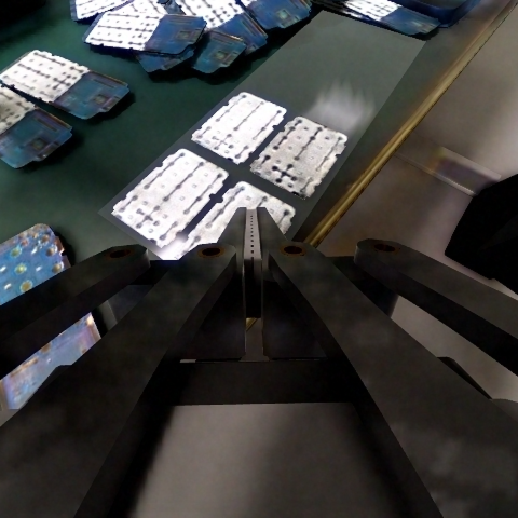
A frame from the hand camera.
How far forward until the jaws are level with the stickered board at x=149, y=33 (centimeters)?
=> ~16.5 cm
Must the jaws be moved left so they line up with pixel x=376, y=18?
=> no
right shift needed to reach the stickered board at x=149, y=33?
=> no
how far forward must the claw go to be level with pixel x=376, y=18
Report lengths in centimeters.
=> ~20.4 cm
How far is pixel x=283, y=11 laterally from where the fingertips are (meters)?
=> right 0.031 m
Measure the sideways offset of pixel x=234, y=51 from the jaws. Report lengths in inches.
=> left 0.6 in
